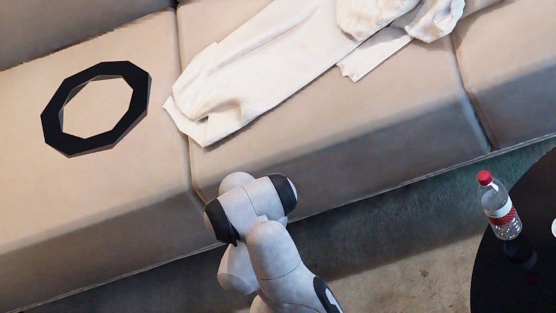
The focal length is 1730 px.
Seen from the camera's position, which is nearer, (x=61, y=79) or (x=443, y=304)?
(x=443, y=304)

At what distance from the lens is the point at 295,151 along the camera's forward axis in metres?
4.343

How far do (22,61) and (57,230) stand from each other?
2.189 ft

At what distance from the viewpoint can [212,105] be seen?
14.727 ft

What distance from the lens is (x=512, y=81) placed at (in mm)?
4230

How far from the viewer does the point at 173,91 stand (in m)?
4.602

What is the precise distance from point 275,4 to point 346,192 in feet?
1.843

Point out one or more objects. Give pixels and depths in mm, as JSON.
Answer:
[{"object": "water bottle", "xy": [490, 197], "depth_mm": 3789}, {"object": "white cloth", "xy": [418, 19], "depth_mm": 4377}, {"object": "white trousers", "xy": [258, 69], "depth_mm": 4523}]

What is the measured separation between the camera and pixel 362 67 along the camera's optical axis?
4.398 metres

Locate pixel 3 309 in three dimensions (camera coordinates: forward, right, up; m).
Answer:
(4.727, -0.748, -0.417)

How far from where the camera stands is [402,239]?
4.569 metres

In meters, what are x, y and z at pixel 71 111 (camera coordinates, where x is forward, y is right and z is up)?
(4.730, -0.564, 0.122)

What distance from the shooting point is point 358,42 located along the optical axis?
445.2cm

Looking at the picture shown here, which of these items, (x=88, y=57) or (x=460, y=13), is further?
(x=88, y=57)

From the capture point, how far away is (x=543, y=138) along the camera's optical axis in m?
4.410

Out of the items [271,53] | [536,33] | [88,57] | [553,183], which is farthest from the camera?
[88,57]

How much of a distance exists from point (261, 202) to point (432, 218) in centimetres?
79.7

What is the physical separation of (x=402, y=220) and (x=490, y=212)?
2.607ft
